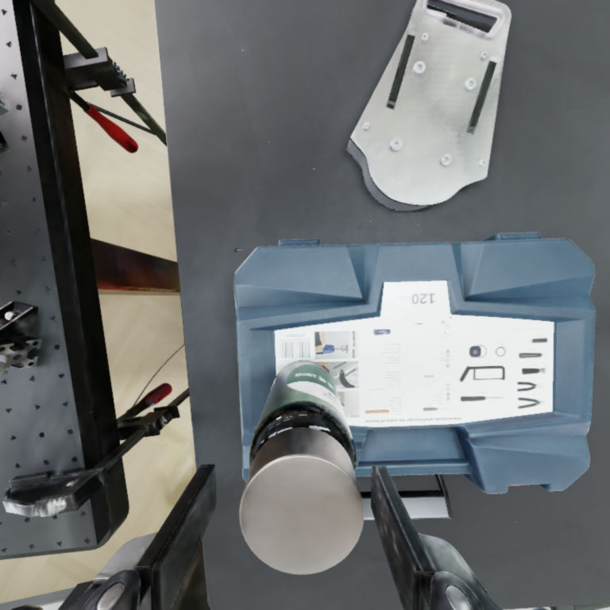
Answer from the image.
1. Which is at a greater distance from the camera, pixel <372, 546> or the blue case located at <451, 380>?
Pixel <372, 546>.
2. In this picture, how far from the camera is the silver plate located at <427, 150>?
25.6 centimeters.
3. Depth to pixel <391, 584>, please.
30.3 centimeters.
